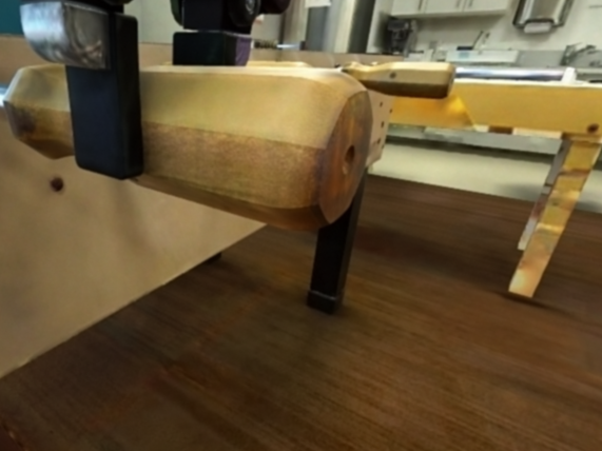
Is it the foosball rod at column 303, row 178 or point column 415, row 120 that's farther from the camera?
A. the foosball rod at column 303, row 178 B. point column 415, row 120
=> B. point column 415, row 120
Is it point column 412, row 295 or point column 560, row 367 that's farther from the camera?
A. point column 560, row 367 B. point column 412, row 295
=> B. point column 412, row 295
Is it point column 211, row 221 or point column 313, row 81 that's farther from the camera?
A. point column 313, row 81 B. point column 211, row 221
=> B. point column 211, row 221
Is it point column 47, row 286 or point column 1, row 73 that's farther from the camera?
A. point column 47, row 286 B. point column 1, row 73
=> A. point column 47, row 286
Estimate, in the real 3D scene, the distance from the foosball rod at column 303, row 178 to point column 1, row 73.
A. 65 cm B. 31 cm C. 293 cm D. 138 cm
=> B. 31 cm
